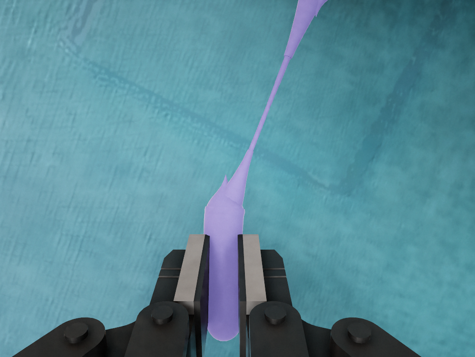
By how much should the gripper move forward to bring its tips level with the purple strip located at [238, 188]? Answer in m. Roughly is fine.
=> 0.01 meters
